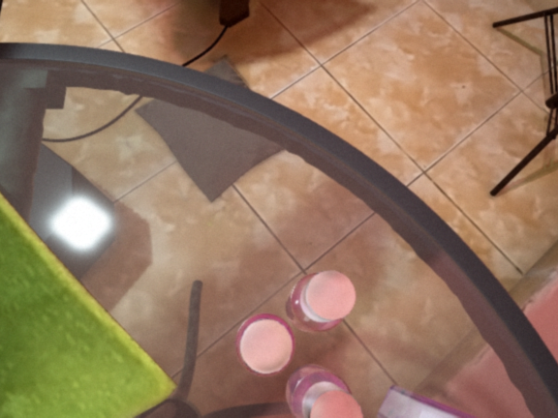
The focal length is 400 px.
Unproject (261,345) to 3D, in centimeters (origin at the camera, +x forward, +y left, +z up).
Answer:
(12.5, 0.6, -4.3)

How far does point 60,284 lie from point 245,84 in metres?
0.96

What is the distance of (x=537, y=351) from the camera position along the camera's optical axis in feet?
0.62

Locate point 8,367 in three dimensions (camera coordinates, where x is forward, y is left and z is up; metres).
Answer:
(0.175, 0.119, -0.070)

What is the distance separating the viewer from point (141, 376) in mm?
176

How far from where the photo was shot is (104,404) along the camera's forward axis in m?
0.17

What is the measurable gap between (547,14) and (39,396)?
4.186ft

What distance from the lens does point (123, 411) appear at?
6.75 inches

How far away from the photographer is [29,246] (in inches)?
7.52

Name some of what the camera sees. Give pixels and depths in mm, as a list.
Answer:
- pink vial cap [321,303]: 130 mm

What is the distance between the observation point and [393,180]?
21.2 cm

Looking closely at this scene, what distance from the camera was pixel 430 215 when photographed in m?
0.21

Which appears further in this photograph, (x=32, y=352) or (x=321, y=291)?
(x=32, y=352)

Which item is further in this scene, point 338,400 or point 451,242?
point 451,242

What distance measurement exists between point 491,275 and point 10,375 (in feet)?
0.76

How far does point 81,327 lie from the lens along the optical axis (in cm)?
18.1

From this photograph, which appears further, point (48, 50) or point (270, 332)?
point (48, 50)

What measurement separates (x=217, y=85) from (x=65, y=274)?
12.7 centimetres
